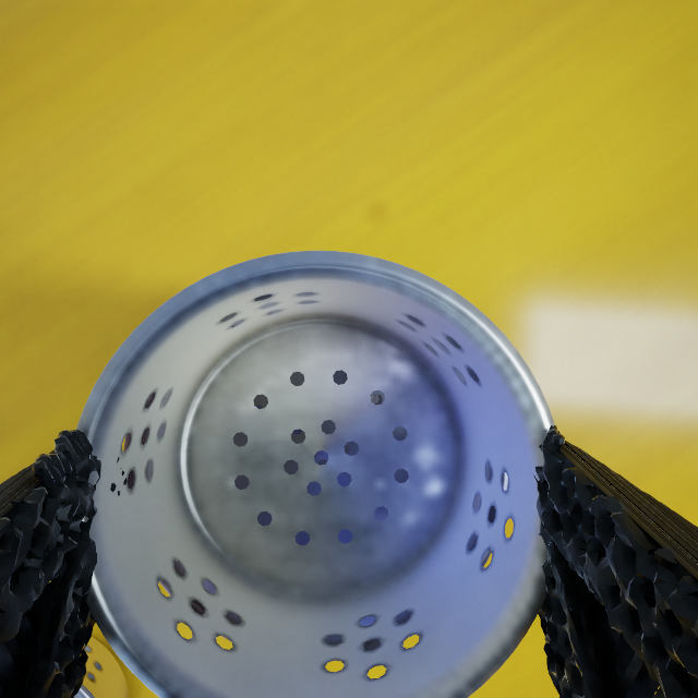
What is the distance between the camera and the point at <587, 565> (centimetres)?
7.6

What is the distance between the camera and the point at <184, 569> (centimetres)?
11.2

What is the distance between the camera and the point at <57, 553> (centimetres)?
7.7

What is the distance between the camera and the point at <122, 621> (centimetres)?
8.9

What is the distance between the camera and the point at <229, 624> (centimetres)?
10.8

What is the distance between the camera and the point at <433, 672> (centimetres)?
9.4

